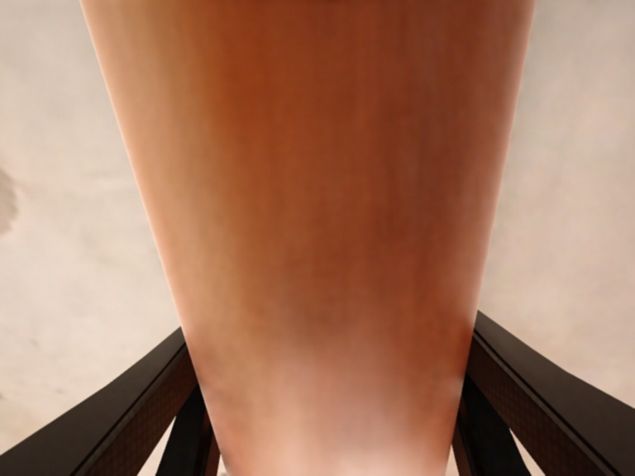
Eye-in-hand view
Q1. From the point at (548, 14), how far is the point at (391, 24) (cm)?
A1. 9.7 centimetres.

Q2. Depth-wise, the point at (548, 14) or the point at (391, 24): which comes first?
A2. The point at (391, 24).

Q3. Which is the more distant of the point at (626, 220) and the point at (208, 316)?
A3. The point at (626, 220).

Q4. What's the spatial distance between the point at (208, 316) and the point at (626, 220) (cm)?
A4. 13.9 centimetres.

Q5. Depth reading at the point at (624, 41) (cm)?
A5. 10.1 centimetres.

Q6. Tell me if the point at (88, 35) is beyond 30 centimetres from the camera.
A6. No.

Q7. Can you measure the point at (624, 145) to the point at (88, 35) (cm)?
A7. 16.1 centimetres.

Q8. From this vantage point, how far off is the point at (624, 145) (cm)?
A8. 11.4 centimetres.

